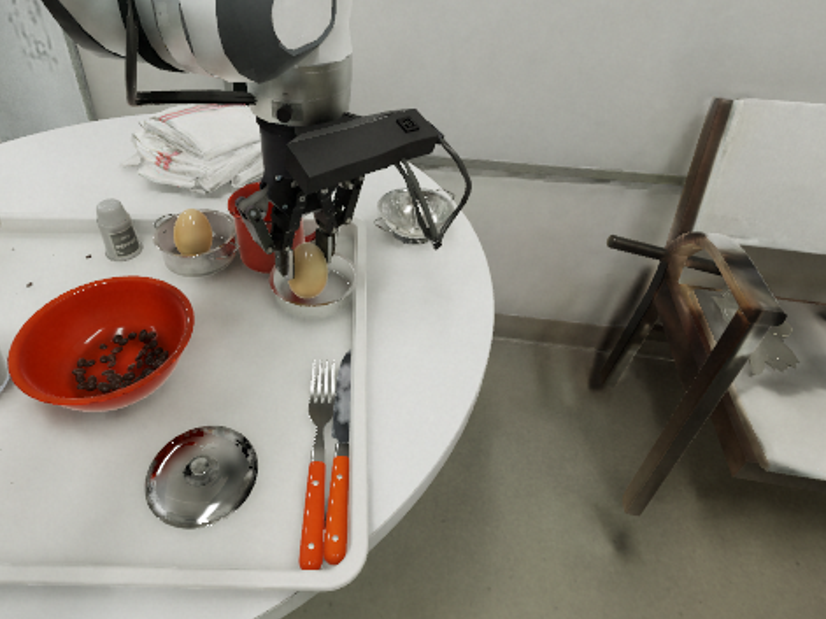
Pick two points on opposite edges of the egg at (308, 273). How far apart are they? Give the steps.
True size ≈ 5.8 cm
Opposite edges: (303, 297), (315, 245)
Apparent size = √((315 - 303)² + (297 - 245)²) = 53 px
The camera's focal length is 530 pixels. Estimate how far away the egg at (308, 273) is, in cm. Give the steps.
Depth = focal length × true size / apparent size = 530 × 5.8 / 53 = 58.0 cm
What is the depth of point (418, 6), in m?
1.02
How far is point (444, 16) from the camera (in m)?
1.03
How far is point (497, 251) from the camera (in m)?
1.37
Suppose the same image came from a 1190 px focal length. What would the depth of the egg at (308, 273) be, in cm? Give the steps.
Depth = focal length × true size / apparent size = 1190 × 5.8 / 53 = 130.2 cm
